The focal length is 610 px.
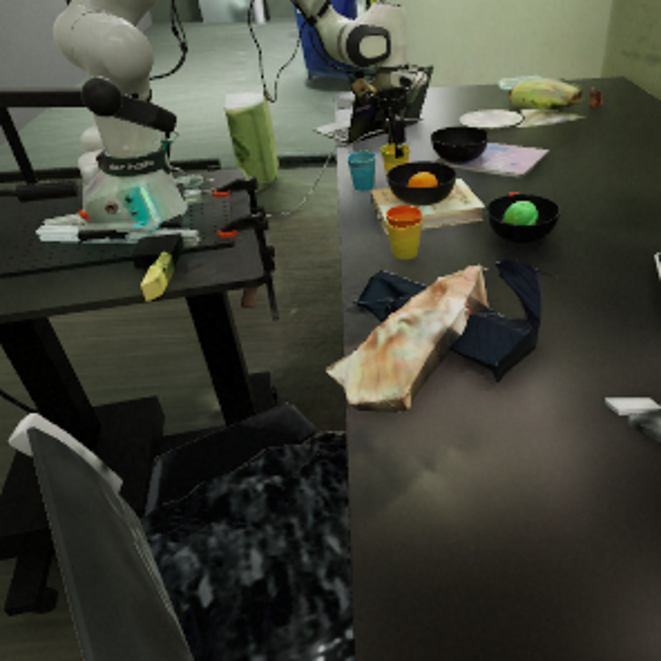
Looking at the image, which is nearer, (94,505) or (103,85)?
(94,505)

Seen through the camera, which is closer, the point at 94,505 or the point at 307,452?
the point at 94,505

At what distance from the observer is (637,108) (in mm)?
2106

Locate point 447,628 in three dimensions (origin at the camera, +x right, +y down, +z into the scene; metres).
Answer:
(0.137, 0.338, 0.658)

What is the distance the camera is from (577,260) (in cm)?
128.7

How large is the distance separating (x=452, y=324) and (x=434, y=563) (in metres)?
0.435

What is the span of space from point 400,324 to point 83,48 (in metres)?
0.744

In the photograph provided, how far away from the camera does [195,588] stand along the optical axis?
30.27 inches

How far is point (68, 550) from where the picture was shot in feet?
1.945

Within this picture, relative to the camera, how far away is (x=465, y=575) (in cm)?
70.9

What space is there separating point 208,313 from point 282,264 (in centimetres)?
139.1

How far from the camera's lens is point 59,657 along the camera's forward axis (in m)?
1.491

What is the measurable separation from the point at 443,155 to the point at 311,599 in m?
1.361

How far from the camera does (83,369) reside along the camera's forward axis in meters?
2.434

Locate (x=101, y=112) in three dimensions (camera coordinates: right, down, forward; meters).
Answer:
(-0.303, -0.296, 0.934)

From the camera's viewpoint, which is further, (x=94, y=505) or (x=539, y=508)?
(x=539, y=508)

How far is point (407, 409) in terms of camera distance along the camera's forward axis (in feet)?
3.162
